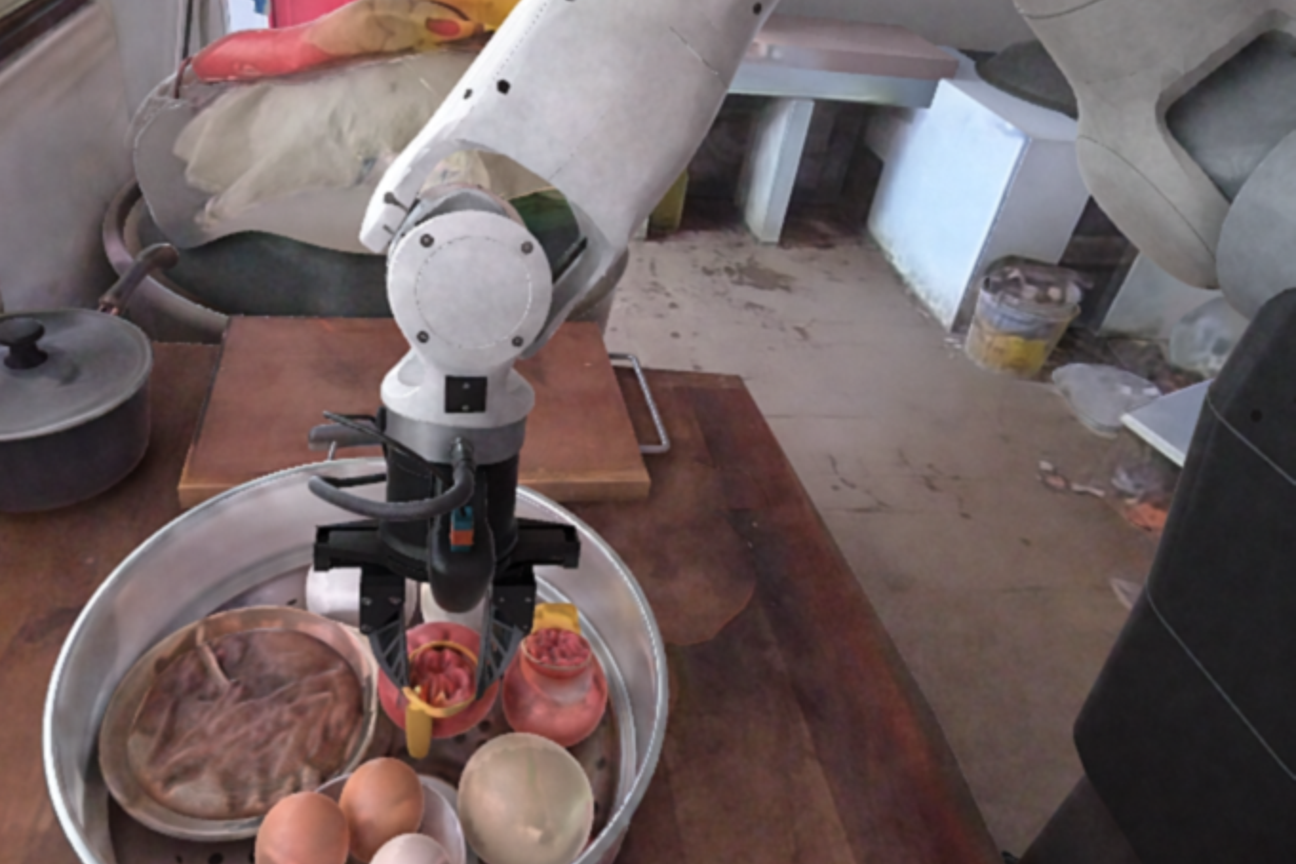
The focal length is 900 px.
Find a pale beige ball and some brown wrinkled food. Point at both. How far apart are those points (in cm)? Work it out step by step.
Pale beige ball: at (537, 794), depth ≈ 50.7 cm
Brown wrinkled food: at (261, 716), depth ≈ 55.6 cm
Offset across the image ≈ 17.3 cm
Depth offset = 55.6 − 50.7 = 4.9 cm
Straight-line distance = √(offset across the image² + depth offset²) = √(17.3² + 4.9²) = 18.0 cm
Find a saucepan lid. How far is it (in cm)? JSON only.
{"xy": [14, 360], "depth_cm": 70.8}
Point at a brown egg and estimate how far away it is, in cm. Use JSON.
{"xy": [307, 863], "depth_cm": 45.0}
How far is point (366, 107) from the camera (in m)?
0.96
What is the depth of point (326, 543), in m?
0.50
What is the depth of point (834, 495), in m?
2.11
